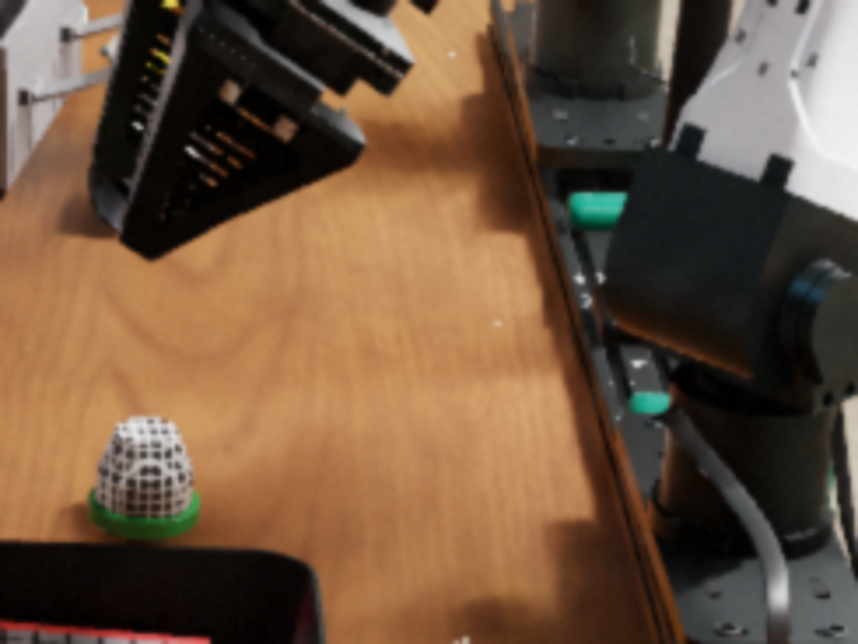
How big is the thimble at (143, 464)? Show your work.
Physical size: about 4.9 cm
Opposite edges: (143, 417), (143, 538)
Size in the image = 538 - 417 = 121 px
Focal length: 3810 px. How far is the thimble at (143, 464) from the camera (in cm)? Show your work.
Distance from the camera = focal length * physical size / size in the image = 3810 * 4.9 / 121 = 154.3 cm
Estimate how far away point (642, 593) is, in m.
1.484
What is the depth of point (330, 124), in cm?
116.2
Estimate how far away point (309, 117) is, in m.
1.160
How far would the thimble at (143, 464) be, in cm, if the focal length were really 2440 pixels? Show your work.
Distance from the camera = focal length * physical size / size in the image = 2440 * 4.9 / 121 = 98.8 cm
